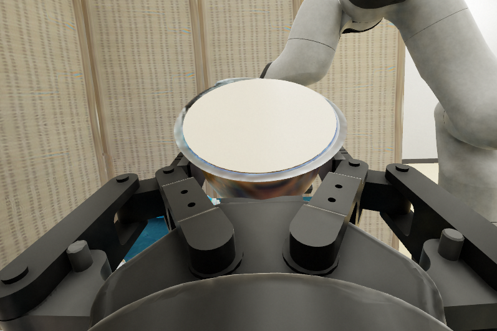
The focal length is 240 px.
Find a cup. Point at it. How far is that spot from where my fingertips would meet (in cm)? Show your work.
Where the fingertips would meet: pixel (261, 152), depth ≈ 15.7 cm
Cup: pixel (246, 116), depth ≈ 13.1 cm
Forward = object depth - fingertip depth = 13.1 - 15.7 = -2.6 cm
Right of the fingertips ≈ -0.8 cm
Down from the fingertips ≈ -2.2 cm
Distance = sqrt(forward^2 + right^2 + down^2) = sqrt((-2.6)^2 + (-0.8)^2 + (-2.2)^2) = 3.5 cm
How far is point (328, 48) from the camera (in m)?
0.50
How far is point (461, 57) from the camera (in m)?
0.43
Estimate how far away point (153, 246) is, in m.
0.07
